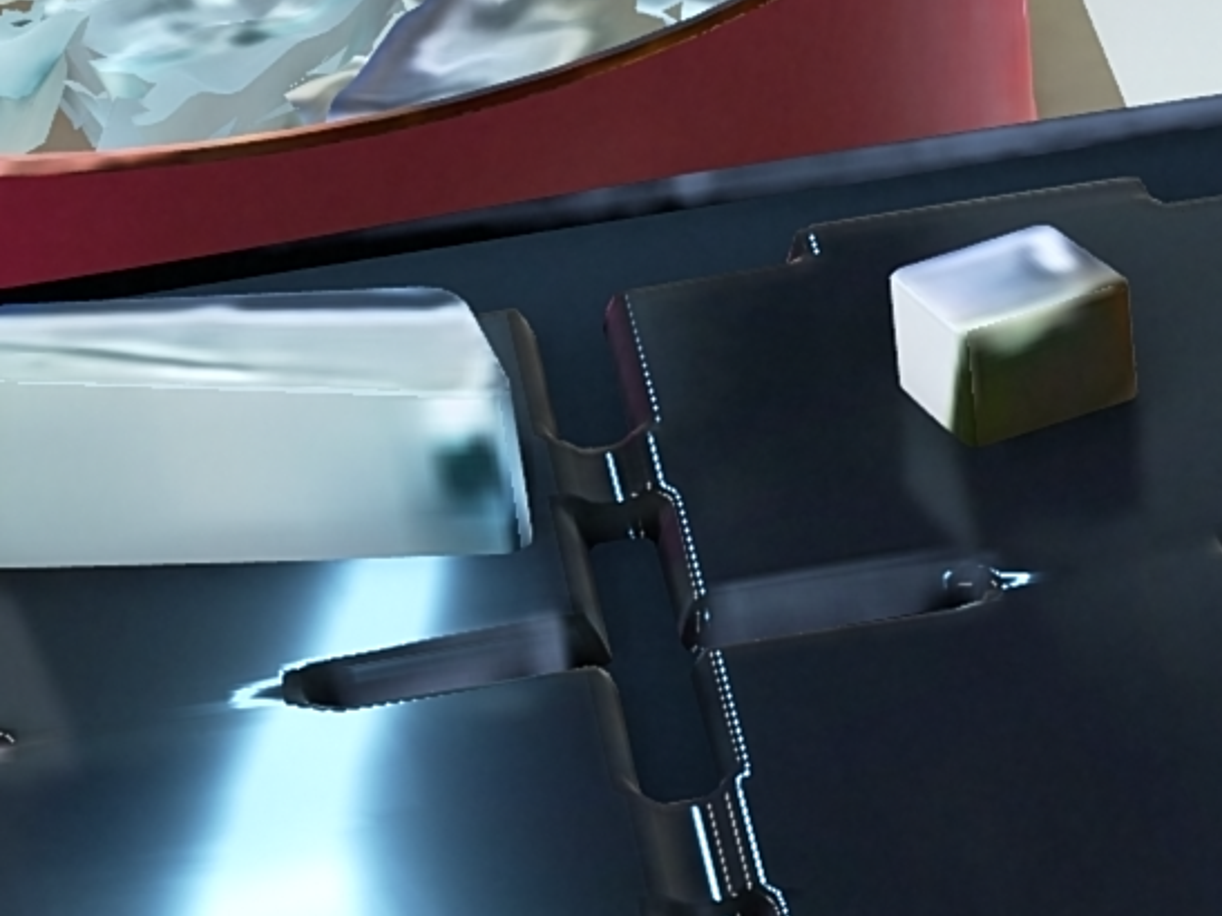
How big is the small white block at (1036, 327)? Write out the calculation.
Physical span ≈ 2.9 cm
Endpoints: (900, 370), (1129, 298)
Span in the image = √((1129 − 900)² + (370 − 298)²) = 240 px
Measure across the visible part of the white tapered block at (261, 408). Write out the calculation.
Physical span ≈ 3.1 cm
Endpoints: (258, 294), (266, 560)
Span in the image = √((266 − 258)² + (560 − 294)²) = 266 px
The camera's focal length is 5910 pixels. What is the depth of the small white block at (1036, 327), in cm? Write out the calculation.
Distance from the camera = focal length × physical span / span in the image = 5910 × 2.9 / 240 = 71.4 cm
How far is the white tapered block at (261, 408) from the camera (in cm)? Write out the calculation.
Distance from the camera = focal length × physical span / span in the image = 5910 × 3.1 / 266 = 68.9 cm
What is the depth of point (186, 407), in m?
0.656
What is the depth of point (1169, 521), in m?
0.661
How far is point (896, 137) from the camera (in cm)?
94.6
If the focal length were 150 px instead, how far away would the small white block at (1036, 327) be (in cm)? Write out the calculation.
Distance from the camera = focal length × physical span / span in the image = 150 × 2.9 / 240 = 1.8 cm
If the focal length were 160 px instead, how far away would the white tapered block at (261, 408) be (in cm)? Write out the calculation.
Distance from the camera = focal length × physical span / span in the image = 160 × 3.1 / 266 = 1.9 cm
